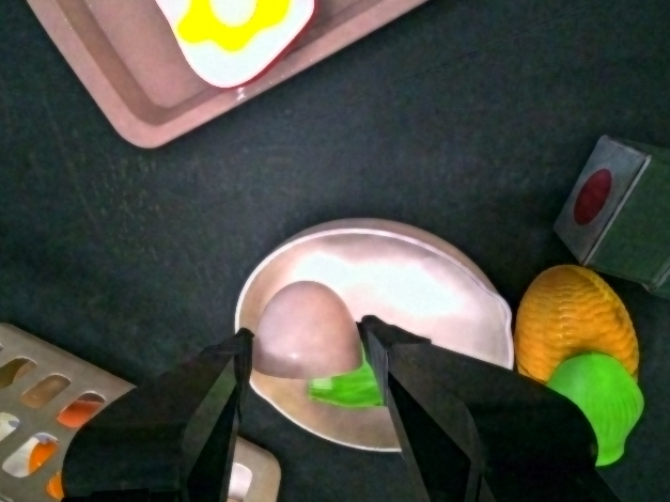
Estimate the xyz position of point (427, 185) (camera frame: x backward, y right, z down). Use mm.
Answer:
(-171, 37, -27)

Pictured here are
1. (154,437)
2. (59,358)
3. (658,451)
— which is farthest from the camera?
(59,358)

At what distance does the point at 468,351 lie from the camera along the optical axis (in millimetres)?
191

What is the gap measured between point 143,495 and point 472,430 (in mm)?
58

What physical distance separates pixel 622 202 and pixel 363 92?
9.3cm

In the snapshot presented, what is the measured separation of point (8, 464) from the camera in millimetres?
307

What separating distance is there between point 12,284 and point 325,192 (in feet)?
0.731

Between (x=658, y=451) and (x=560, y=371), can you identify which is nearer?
(x=560, y=371)

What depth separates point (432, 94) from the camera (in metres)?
0.157

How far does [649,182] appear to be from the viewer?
12.2 cm

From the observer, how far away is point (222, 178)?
0.187 metres

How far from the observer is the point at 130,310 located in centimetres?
23.3

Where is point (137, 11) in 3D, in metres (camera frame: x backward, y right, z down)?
(-0.160, -0.083, -0.099)

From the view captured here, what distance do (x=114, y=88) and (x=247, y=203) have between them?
0.074 m

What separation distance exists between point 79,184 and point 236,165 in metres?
0.093

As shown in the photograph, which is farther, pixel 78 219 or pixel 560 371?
pixel 78 219

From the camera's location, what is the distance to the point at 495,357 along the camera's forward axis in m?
0.178

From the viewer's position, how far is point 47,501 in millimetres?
174

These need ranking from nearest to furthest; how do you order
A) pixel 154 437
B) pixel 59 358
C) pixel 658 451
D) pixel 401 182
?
1. pixel 154 437
2. pixel 401 182
3. pixel 658 451
4. pixel 59 358

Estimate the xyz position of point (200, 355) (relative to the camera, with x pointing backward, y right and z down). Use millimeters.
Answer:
(-114, -40, 30)

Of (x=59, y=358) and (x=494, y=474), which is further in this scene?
(x=59, y=358)

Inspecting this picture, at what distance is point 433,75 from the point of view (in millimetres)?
154

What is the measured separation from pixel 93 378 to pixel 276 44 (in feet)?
0.748
